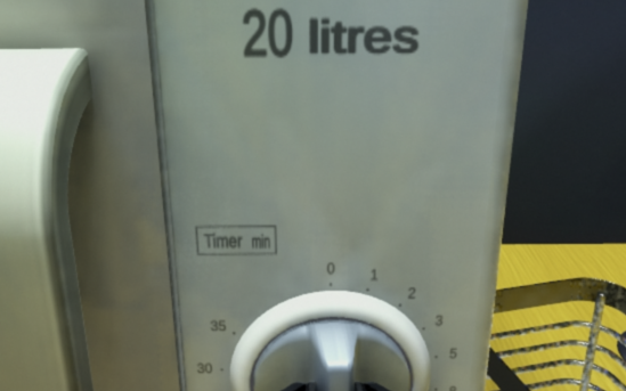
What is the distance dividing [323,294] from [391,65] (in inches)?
2.22

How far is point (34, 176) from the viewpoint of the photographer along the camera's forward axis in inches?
4.77

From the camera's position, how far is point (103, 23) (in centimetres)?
14.1

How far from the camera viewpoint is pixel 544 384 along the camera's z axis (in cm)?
30.5

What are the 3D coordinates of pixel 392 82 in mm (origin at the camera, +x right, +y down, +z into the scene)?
(17, -24, 147)

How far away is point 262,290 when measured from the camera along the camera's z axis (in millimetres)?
166

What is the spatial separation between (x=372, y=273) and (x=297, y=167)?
32 millimetres

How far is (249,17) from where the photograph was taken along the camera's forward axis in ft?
0.47

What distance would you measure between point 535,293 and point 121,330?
181 mm

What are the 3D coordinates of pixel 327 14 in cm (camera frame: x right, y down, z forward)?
(0.3, -3.7, 14.2)

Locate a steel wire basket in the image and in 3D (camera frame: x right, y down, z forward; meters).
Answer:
[596,288], at (0.118, 0.039, 0.291)

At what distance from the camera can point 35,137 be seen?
0.12 meters

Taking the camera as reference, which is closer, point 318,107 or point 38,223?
point 38,223

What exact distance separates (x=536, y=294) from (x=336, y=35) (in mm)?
183

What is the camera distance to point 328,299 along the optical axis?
165 mm

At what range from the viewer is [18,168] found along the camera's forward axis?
0.398ft

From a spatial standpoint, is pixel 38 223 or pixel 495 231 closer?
pixel 38 223

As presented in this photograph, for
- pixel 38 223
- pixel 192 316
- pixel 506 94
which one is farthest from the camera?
pixel 192 316
